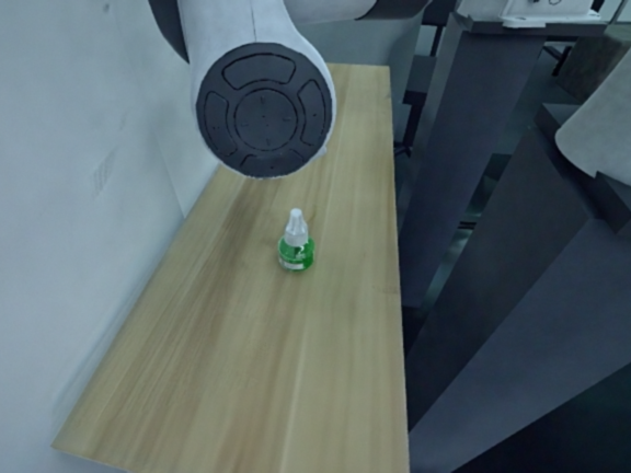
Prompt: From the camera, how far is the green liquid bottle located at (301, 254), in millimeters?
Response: 392 millimetres

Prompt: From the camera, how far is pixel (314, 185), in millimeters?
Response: 540 millimetres

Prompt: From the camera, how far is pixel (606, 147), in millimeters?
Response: 260 millimetres

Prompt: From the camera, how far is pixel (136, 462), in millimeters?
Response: 262 millimetres

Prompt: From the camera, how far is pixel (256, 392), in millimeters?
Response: 308 millimetres

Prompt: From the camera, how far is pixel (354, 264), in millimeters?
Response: 425 millimetres

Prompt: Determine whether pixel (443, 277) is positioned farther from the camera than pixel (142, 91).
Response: Yes

